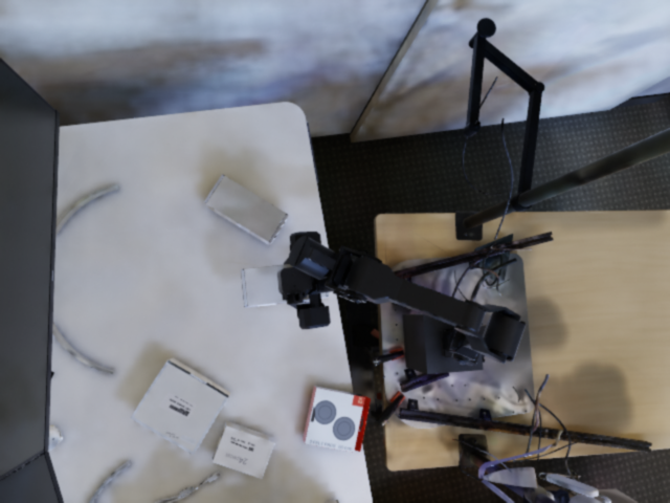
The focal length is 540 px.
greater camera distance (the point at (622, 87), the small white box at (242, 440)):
The point at (622, 87).
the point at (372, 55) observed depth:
1.57 metres.
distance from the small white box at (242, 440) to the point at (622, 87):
2.01 metres.
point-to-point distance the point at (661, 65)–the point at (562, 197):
0.64 metres.
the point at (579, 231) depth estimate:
1.59 metres.
